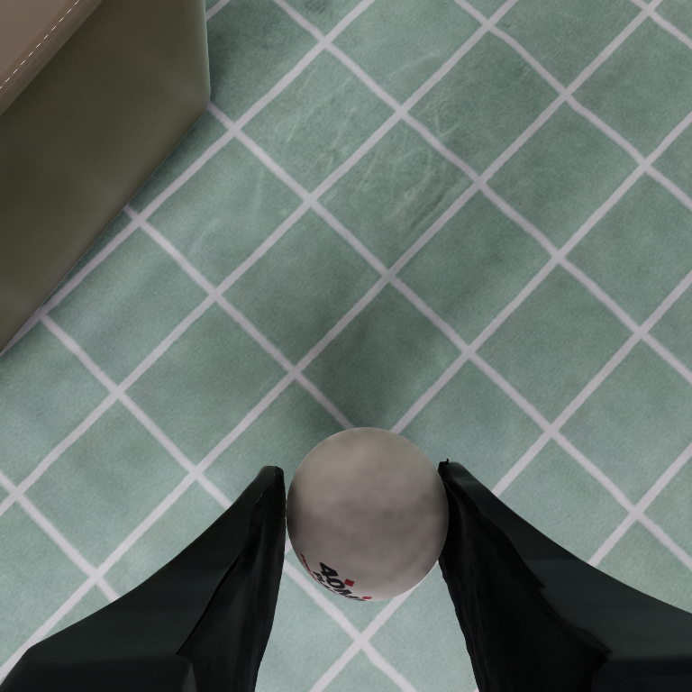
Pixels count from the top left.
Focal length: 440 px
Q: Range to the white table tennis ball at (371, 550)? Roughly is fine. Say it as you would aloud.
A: Nine centimetres
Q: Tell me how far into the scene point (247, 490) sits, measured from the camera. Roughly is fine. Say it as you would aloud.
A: Ten centimetres
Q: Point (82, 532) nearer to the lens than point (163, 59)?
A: No
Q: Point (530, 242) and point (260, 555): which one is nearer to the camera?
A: Point (260, 555)
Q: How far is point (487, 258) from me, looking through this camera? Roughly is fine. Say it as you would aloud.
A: Sixteen centimetres
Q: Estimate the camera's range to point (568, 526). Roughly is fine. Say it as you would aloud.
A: Fifteen centimetres
